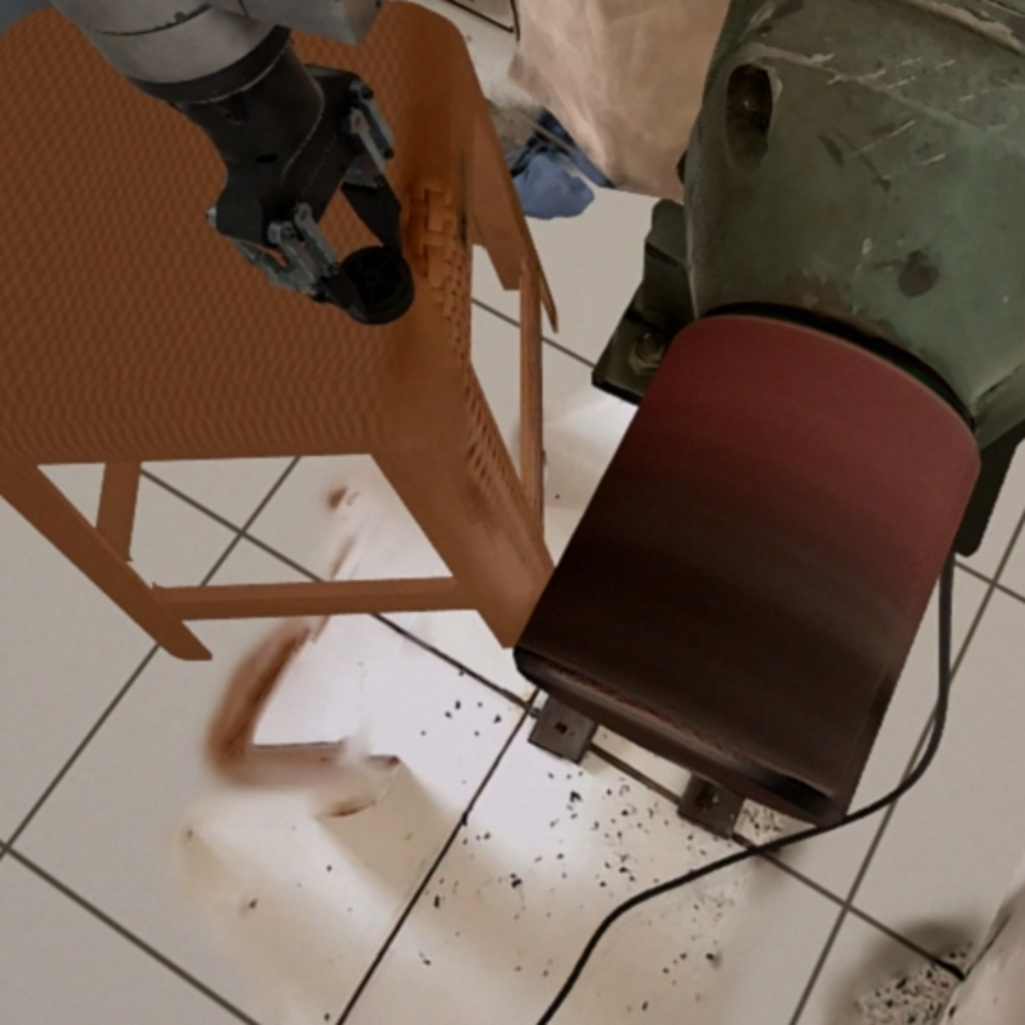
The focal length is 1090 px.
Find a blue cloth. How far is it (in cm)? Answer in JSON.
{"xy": [539, 194], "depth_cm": 113.1}
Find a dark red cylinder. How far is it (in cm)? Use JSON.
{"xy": [721, 656], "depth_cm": 20.6}
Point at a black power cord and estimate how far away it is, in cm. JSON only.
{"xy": [900, 789], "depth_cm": 82.4}
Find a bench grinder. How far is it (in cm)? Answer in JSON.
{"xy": [933, 211], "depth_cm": 22.8}
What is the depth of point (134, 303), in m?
0.587
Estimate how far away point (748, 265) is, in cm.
24.5
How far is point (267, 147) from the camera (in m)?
0.438
